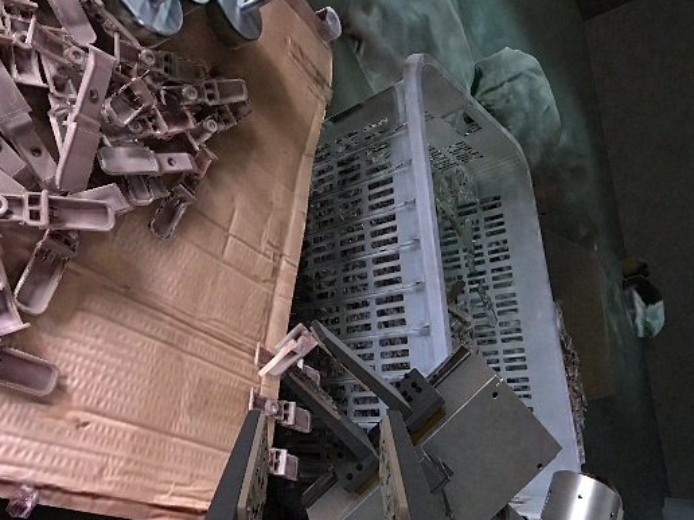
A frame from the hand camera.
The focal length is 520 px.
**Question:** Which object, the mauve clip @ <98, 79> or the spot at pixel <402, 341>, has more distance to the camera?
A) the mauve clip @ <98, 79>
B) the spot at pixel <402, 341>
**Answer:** B)

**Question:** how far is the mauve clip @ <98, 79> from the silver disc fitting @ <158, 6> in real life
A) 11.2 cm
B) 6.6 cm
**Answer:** A)

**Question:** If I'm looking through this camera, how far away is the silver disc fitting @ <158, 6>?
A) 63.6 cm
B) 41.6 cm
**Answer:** B)

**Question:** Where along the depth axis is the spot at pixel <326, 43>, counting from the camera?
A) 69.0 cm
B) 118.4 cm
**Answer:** A)

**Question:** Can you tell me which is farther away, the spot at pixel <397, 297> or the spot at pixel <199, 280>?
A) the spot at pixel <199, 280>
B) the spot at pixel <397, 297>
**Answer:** B)

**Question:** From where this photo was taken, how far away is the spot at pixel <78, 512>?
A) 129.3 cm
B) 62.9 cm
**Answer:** B)

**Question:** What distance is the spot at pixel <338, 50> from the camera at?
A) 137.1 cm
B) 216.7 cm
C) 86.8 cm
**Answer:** A)

